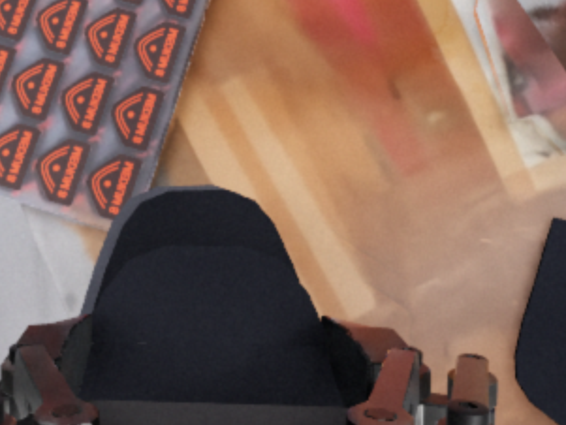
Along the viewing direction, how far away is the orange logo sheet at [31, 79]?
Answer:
0.422m.
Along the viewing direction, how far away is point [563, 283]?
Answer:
0.446m.
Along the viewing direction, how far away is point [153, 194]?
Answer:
0.315m.
